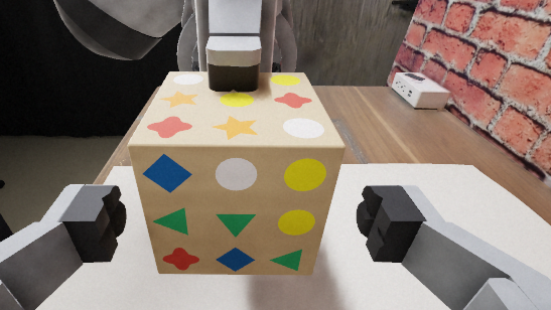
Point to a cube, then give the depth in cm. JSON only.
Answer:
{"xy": [263, 198], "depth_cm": 8.1}

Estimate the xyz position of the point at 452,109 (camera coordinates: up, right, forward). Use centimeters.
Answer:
(11.1, 41.7, 77.1)

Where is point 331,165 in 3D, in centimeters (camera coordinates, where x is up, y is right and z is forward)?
(-0.3, 1.4, 7.7)

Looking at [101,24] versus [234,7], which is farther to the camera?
[101,24]

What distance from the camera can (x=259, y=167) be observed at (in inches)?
2.95

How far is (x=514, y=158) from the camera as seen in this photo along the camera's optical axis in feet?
1.98

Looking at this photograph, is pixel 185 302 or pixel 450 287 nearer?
pixel 450 287

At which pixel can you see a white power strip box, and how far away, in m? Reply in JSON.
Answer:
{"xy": [423, 87], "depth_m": 0.762}

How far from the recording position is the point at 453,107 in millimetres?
768

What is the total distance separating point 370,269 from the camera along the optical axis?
35.2 centimetres

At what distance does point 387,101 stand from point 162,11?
675 millimetres

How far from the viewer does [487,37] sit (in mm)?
674

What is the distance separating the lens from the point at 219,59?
0.297ft

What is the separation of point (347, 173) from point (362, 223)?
1.340ft

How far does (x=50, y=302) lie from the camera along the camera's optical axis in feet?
0.89

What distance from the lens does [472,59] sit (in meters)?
0.71

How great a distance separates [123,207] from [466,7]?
2.844 ft

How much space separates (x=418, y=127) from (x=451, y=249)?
2.188 feet

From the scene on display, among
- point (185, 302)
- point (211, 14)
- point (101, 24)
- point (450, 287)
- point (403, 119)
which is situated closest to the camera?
point (450, 287)
